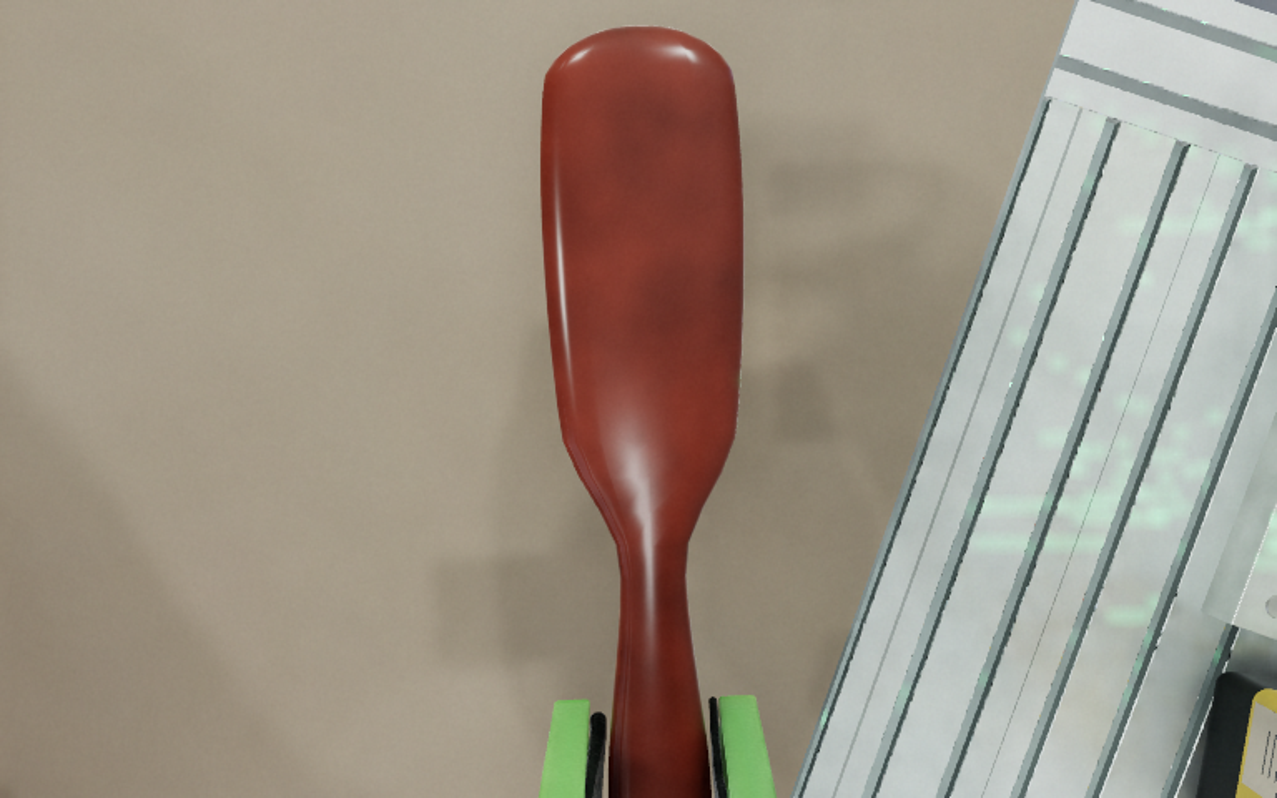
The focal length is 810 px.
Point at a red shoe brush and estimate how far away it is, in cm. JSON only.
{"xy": [634, 206], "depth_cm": 13.5}
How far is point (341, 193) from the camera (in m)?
0.21
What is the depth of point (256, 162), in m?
0.21
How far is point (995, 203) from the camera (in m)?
0.21
